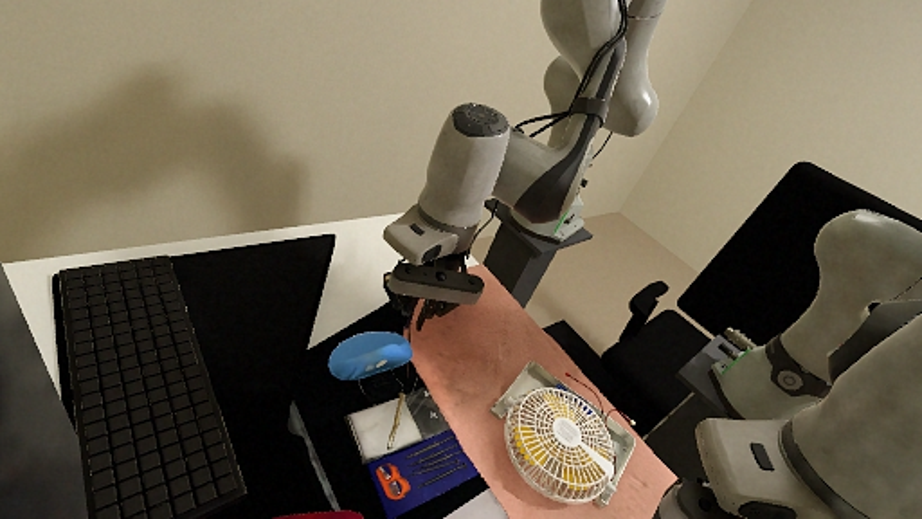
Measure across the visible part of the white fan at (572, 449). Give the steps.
Actual span ≈ 15.8 cm
Opposite edges: (504, 430), (615, 461)
Apparent span = √((615 - 504)² + (461 - 430)²) = 115 px
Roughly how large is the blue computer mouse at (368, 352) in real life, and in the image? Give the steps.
Actual span ≈ 12.7 cm
Opposite edges: (329, 366), (407, 340)
Apparent span = √((407 - 329)² + (366 - 340)²) = 82 px
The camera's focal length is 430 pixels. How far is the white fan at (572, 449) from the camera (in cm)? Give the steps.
Distance = focal length · actual span / apparent span = 430 · 15.8 / 115 = 59.1 cm
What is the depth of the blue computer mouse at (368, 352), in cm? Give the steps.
Distance = focal length · actual span / apparent span = 430 · 12.7 / 82 = 66.6 cm
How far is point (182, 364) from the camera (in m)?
0.543
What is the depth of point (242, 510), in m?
0.464
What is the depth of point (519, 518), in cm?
54.6
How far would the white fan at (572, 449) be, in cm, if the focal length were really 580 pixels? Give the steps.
Distance = focal length · actual span / apparent span = 580 · 15.8 / 115 = 79.7 cm
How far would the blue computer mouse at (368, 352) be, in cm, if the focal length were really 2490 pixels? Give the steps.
Distance = focal length · actual span / apparent span = 2490 · 12.7 / 82 = 385.6 cm
